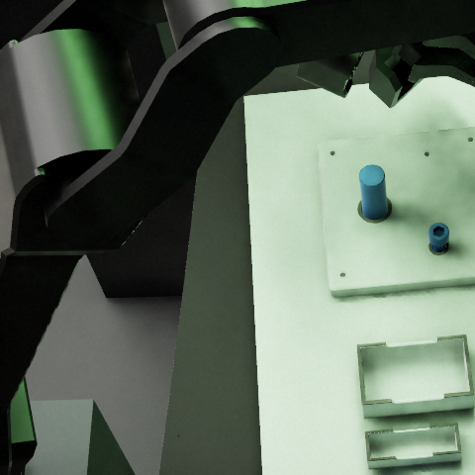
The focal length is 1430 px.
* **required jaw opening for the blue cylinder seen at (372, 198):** 1.5 centimeters.
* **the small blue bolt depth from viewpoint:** 87.8 centimeters.
